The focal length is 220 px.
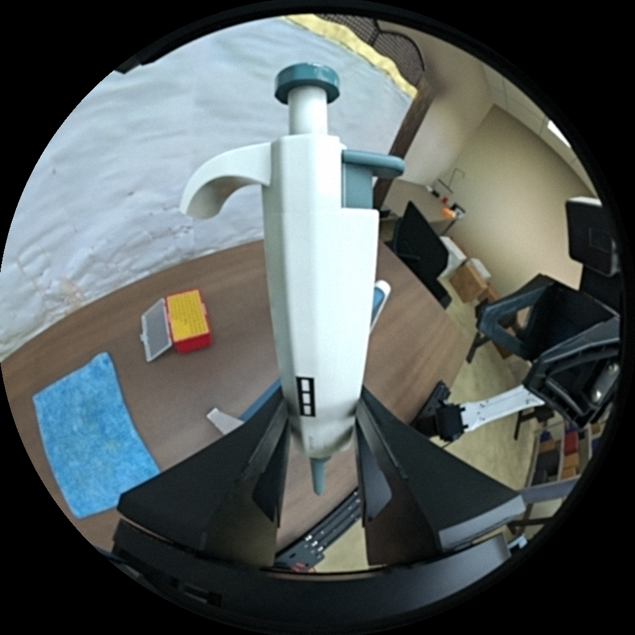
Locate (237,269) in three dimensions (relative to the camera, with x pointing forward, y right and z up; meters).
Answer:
(0.598, -0.230, 0.138)

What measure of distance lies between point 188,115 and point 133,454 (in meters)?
0.673

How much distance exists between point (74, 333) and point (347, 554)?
5.178ft

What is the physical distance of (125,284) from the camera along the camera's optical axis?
44.7 cm

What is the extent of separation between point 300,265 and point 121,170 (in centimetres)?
50.6

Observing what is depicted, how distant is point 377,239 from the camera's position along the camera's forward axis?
3.199ft

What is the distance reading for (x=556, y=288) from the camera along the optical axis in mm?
88

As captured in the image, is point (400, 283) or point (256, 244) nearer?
point (256, 244)

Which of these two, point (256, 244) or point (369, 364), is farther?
point (256, 244)

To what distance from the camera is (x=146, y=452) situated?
0.281m

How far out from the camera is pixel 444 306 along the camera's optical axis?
4.597 feet

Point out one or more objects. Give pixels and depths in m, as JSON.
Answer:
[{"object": "blue cloth", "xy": [84, 395], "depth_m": 0.266}]

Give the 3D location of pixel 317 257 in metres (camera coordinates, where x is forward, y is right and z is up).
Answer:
(0.049, 0.000, 0.014)

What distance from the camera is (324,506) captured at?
0.346 m

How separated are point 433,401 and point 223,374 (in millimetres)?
557

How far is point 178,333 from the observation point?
38.4 cm

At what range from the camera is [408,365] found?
62.7 cm

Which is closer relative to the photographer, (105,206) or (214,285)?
(105,206)
